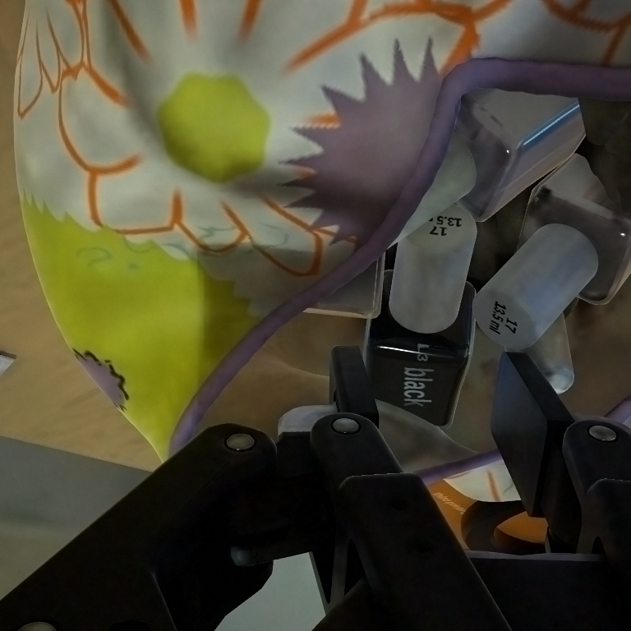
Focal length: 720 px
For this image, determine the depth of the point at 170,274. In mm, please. The camera is 142 mm from the point at 170,274.
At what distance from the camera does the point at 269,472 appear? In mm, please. It's roughly 117 mm from the lens.
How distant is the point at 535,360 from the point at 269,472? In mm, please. It comes to 92 mm.
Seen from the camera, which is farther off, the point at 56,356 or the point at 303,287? Farther: the point at 56,356
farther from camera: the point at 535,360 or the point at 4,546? The point at 4,546 lies farther out.
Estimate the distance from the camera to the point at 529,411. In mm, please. Its depth is about 147 mm.
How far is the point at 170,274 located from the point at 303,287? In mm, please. Straight line: 26 mm.
